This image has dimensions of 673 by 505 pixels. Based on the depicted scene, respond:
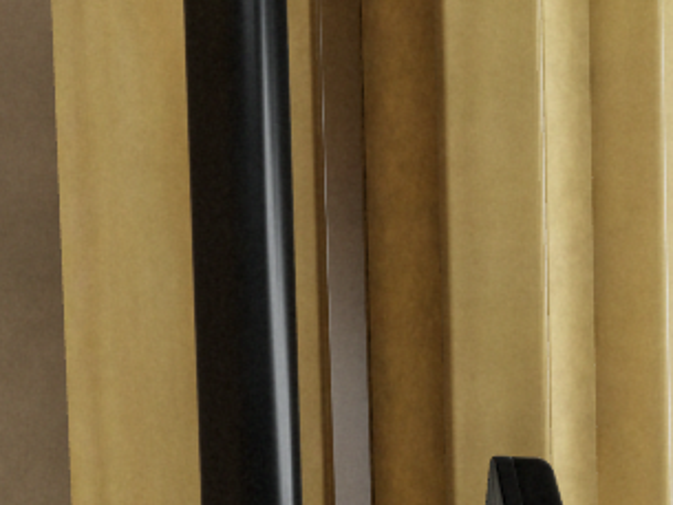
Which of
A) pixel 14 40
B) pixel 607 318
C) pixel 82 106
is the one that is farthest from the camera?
pixel 14 40

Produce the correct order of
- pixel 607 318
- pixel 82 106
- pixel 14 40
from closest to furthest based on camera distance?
pixel 607 318
pixel 82 106
pixel 14 40

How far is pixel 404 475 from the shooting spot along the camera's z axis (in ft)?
0.62

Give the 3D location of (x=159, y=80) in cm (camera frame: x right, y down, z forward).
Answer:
(-3.3, -3.3, 23.0)

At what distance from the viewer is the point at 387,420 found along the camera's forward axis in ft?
0.63

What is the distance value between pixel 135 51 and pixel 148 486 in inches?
3.38

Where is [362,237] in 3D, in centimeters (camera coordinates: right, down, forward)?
(0.4, -0.2, 19.6)

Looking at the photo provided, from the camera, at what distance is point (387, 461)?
0.635ft

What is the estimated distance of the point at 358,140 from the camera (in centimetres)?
19.6

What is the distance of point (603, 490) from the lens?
15.9cm

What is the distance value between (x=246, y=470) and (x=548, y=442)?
0.128ft

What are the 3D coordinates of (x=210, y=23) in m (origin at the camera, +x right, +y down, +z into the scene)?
(-0.016, -0.029, 0.153)

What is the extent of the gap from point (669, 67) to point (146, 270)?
0.389 ft

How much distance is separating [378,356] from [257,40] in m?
0.07

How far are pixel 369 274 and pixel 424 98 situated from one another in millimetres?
30

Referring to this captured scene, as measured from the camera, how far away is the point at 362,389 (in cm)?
19.6

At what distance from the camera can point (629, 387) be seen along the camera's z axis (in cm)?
15.6

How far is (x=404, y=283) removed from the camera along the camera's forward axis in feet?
0.62

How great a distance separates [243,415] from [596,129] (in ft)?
0.19

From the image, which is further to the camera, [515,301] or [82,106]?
[82,106]

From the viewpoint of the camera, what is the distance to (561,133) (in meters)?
0.16

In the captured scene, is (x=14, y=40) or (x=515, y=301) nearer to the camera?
(x=515, y=301)
